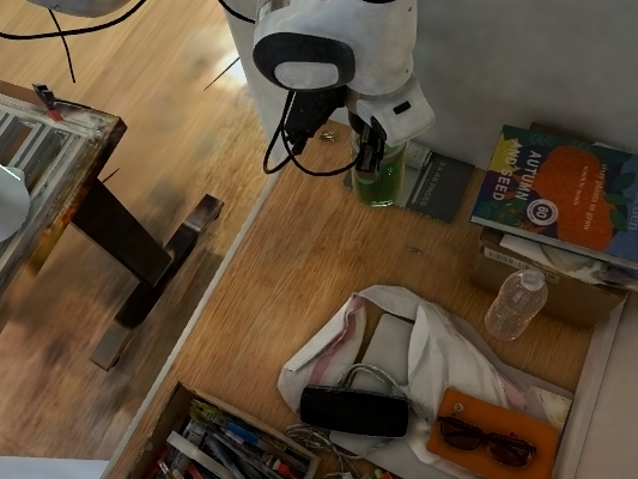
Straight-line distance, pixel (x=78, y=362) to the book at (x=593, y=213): 154 centimetres.
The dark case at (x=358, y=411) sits 79 centimetres from the camera.
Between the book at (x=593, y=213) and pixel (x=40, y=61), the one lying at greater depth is pixel (x=40, y=61).
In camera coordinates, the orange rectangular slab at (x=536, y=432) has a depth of 77 centimetres.
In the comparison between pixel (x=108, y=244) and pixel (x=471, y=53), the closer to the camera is pixel (x=471, y=53).
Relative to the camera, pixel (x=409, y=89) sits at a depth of 63 centimetres.
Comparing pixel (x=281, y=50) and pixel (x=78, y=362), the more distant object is pixel (x=78, y=362).
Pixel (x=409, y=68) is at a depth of 61 centimetres.
